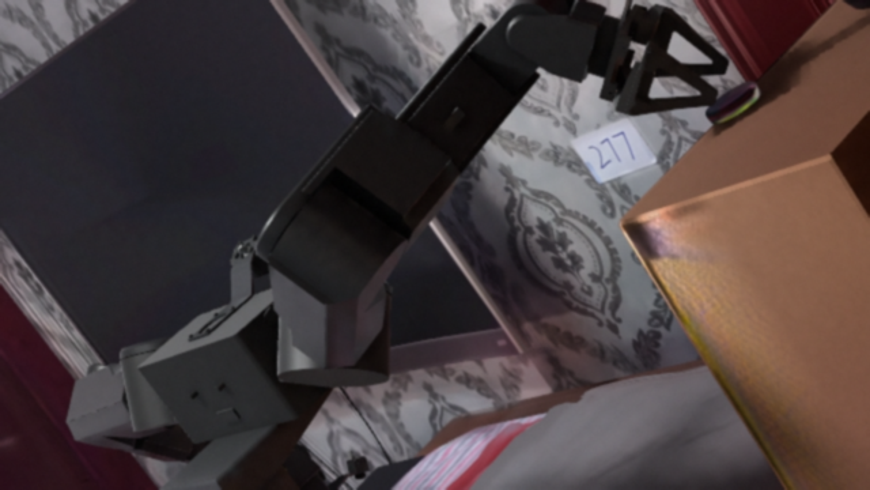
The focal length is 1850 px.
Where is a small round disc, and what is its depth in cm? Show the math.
Location: (741, 95)
Edges: (708, 119), (758, 85)
Span in pixels = √((758 − 708)² + (119 − 85)²) = 60 px
Real span ≈ 5.5 cm
Distance = focal length × real span ÷ span in pixels = 1850 × 5.5 ÷ 60 = 169.6 cm
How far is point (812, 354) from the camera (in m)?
1.56
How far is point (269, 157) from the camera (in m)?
2.96
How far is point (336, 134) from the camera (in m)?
2.75
